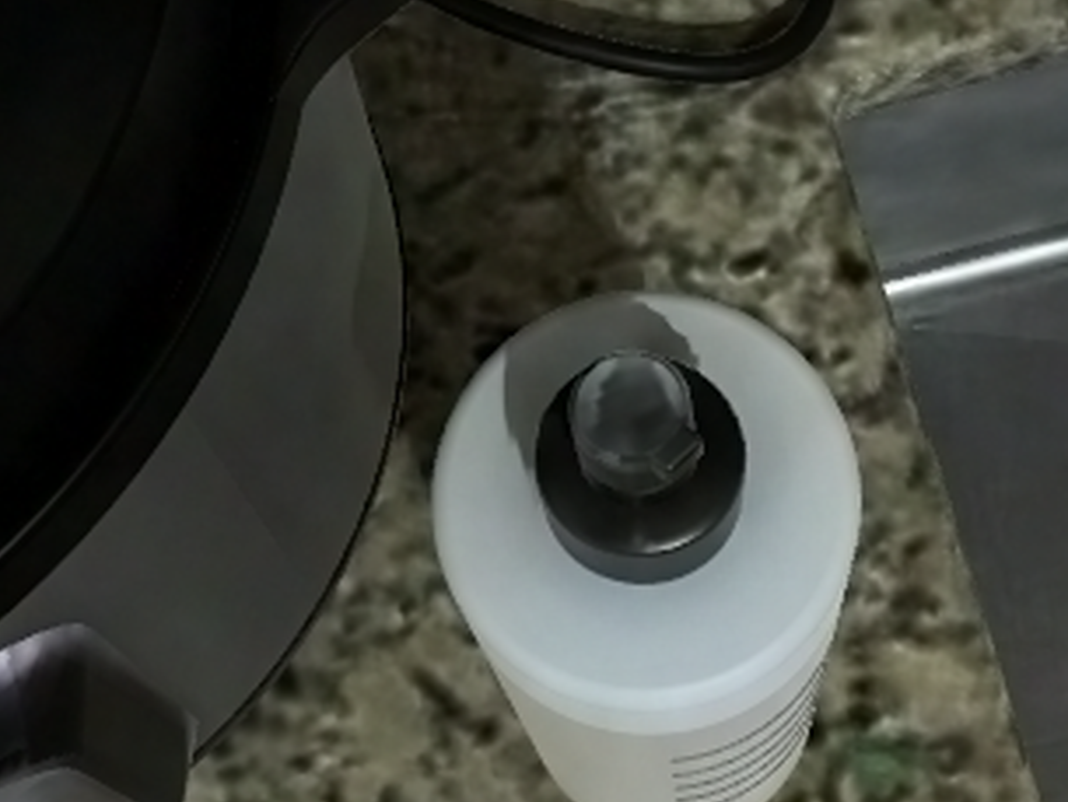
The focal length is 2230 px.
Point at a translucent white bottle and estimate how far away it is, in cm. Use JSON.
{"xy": [709, 684], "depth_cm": 30.0}
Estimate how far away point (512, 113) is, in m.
0.528
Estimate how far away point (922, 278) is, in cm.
66.7
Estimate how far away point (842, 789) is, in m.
0.465
